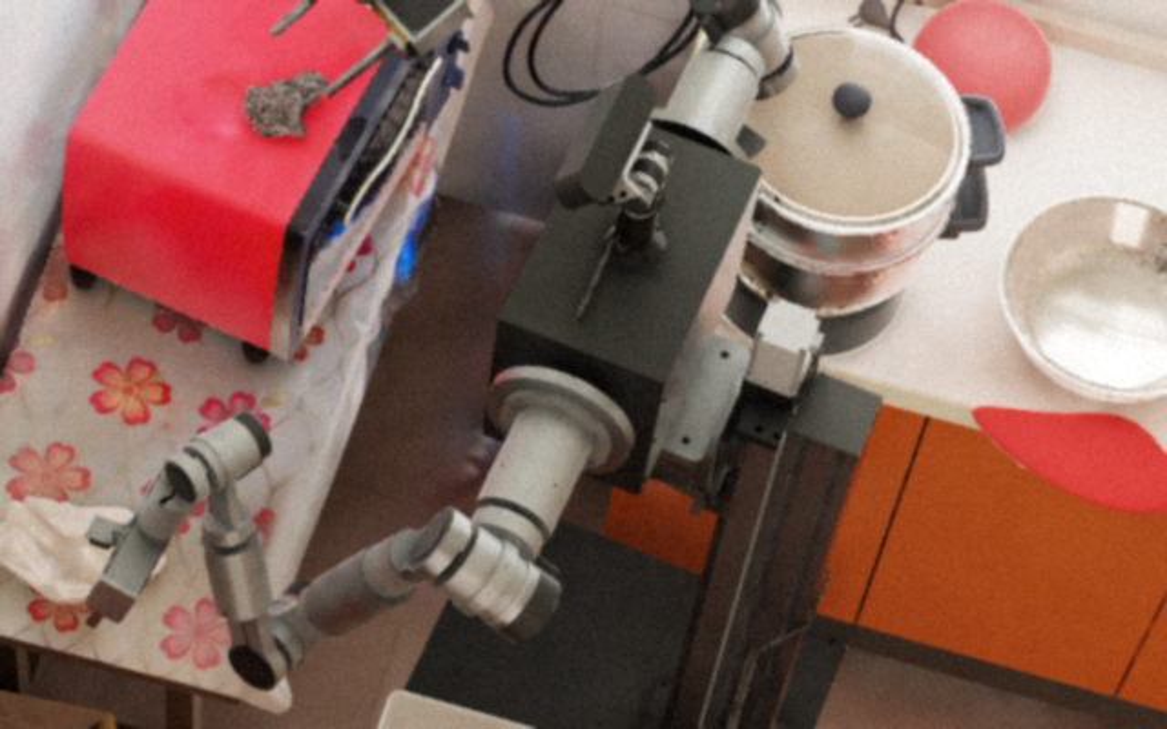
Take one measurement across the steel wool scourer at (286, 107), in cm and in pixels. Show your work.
True span ≈ 8.3 cm
Endpoints: (247, 118), (317, 100)
Apparent span = √((317 − 247)² + (118 − 100)²) = 72 px
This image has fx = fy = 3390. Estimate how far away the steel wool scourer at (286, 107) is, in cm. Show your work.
Depth = focal length × true span / apparent span = 3390 × 8.3 / 72 = 390.8 cm
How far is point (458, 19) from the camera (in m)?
3.805
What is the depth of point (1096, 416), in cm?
408.6
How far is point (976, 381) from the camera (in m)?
4.125
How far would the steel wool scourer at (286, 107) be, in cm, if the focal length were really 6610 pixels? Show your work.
Depth = focal length × true span / apparent span = 6610 × 8.3 / 72 = 762.0 cm
